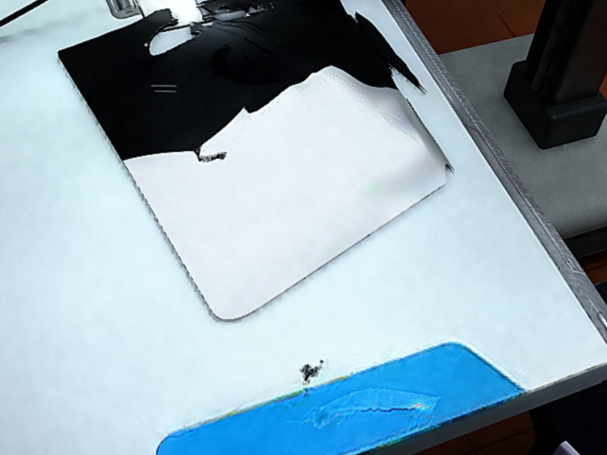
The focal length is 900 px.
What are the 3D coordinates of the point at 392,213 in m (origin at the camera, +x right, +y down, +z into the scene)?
(0.082, -0.013, 0.828)

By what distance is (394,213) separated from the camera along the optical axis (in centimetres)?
82.8

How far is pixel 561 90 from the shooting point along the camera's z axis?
5.213ft

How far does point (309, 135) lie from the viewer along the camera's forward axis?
88.0 centimetres

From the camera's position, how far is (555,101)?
161.1 cm

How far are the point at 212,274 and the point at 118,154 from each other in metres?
0.165

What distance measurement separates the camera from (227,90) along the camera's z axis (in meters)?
0.911

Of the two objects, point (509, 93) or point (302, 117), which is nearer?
point (302, 117)

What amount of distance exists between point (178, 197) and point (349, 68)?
0.786 ft

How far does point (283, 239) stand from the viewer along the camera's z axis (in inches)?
31.67

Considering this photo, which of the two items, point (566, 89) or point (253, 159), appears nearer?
point (253, 159)

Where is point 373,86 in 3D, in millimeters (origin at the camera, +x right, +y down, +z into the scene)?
(72, -144, 926)

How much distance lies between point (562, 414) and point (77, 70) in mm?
620

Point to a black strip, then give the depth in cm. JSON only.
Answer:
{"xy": [6, 20], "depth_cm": 92.4}

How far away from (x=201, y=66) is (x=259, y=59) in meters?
0.059

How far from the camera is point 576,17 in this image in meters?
1.463

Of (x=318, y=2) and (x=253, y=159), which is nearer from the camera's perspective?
(x=253, y=159)

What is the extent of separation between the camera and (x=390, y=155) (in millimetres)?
872
